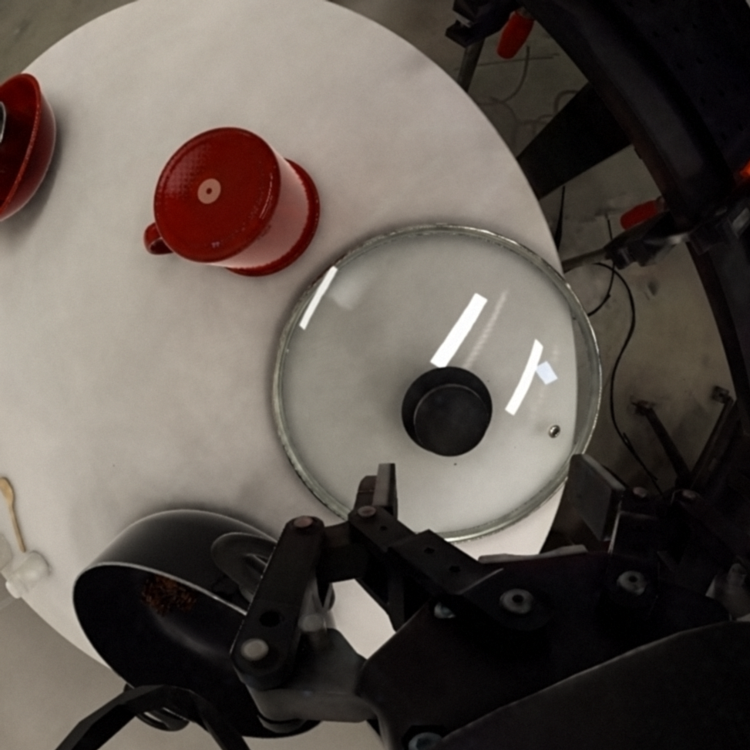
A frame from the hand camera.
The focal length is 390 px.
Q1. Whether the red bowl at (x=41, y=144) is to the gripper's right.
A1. No.

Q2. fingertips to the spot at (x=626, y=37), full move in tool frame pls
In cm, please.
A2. Right 10.5 cm / up 25.4 cm / forward 3.7 cm.

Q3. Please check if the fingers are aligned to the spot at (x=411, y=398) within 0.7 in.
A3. No.

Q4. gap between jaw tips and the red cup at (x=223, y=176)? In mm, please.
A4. 197 mm.

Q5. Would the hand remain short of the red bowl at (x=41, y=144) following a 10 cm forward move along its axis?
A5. No.

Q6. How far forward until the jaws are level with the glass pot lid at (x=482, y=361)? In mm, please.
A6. 92 mm.

